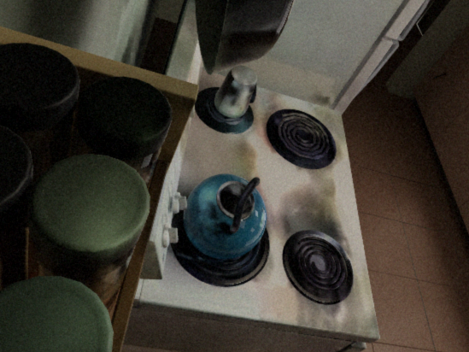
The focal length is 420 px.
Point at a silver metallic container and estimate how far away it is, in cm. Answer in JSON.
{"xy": [243, 77], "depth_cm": 119.2}
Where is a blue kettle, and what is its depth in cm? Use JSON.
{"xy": [227, 215], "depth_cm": 89.2}
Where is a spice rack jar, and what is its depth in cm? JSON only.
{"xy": [76, 217], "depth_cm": 14.5}
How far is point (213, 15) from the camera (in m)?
0.445
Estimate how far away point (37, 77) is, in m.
0.176
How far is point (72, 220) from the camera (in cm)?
14.3
